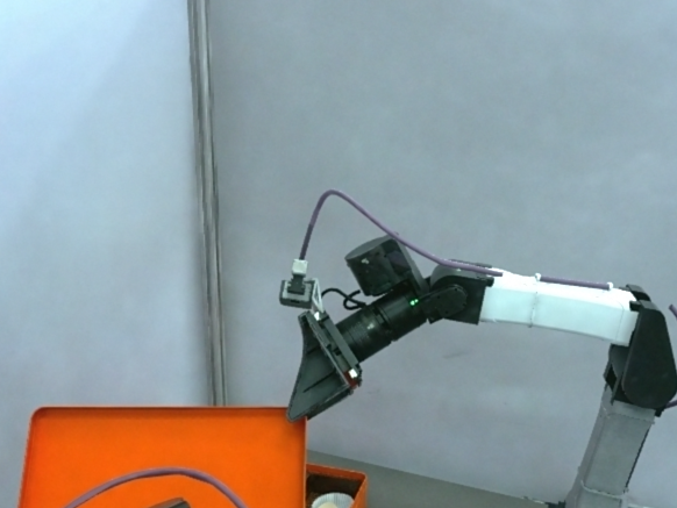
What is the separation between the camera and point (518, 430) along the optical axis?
4.308 ft

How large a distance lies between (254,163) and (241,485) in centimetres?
68.5

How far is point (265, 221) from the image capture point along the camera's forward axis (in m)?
1.41

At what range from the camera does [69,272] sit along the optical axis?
1.13 metres

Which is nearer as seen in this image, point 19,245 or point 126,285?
point 19,245

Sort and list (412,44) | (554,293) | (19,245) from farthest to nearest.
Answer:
(412,44)
(19,245)
(554,293)

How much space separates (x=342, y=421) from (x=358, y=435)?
42mm

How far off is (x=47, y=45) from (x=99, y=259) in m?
0.33

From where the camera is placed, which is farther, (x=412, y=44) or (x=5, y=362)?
(x=412, y=44)

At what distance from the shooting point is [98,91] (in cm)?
114.2

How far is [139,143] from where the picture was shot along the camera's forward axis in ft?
4.08

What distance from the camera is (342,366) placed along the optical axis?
885mm

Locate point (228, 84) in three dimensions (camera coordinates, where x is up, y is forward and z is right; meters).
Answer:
(0.310, 1.361, -0.200)

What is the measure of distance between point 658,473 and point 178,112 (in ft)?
3.45

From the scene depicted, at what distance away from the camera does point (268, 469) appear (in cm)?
86.5

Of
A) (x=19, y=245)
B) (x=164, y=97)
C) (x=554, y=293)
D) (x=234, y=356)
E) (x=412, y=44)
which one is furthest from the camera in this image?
(x=234, y=356)

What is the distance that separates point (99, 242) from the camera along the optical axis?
1183mm

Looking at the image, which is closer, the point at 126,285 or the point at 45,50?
the point at 45,50

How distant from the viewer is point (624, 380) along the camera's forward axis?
0.85 m

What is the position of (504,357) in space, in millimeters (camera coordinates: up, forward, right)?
(-183, 1287, 293)

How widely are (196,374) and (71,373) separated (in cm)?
36.0

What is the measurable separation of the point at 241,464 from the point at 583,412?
2.183 feet

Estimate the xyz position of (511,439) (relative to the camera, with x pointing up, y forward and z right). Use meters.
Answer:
(-0.340, 1.323, 0.315)
